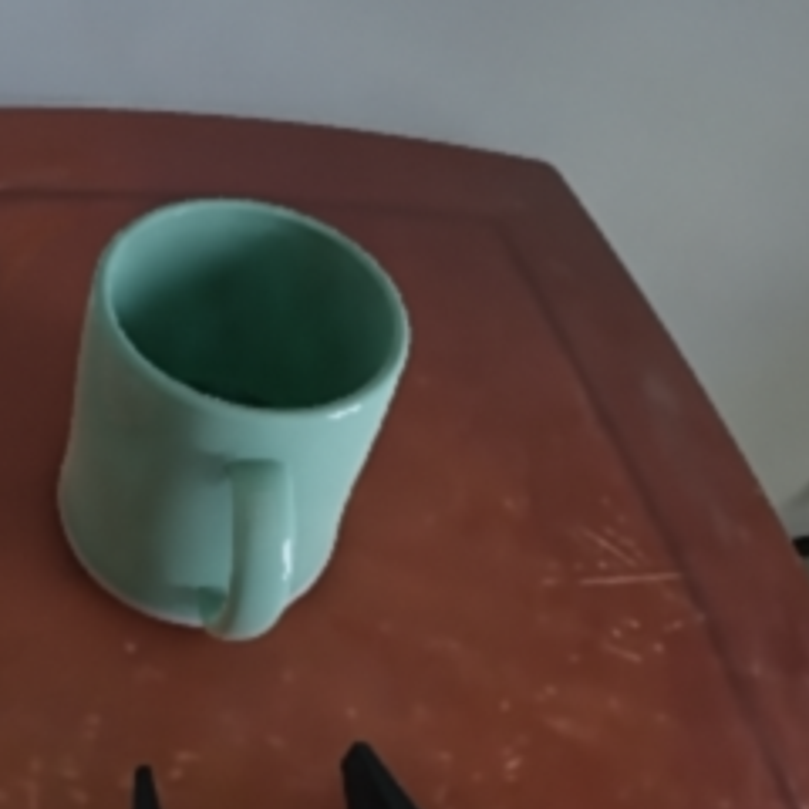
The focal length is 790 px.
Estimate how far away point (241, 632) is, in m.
0.194
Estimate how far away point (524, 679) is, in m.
0.277
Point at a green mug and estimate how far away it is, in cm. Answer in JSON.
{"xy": [170, 470], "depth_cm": 18.8}
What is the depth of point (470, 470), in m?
0.326
